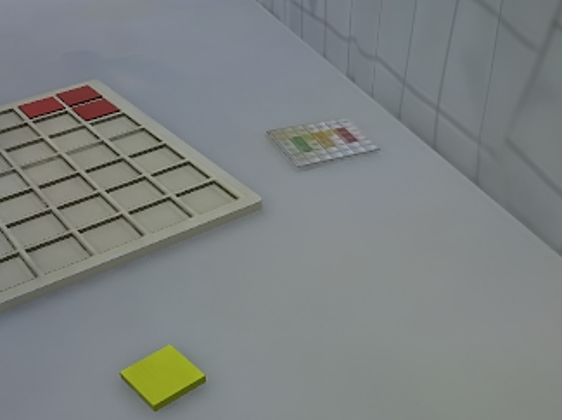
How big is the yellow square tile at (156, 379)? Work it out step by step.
Physical size ~ 2.5 cm
Edge pixels: (136, 392), (189, 361)
Size in the image = sqrt((189 - 136)**2 + (392 - 361)**2) = 61 px
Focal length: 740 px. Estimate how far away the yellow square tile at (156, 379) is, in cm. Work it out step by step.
Distance = focal length * physical size / size in the image = 740 * 2.5 / 61 = 30.3 cm
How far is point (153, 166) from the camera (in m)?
0.430
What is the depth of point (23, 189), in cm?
41.3
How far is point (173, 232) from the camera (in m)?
0.370
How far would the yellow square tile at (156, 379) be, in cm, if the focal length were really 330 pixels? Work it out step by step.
Distance = focal length * physical size / size in the image = 330 * 2.5 / 61 = 13.5 cm
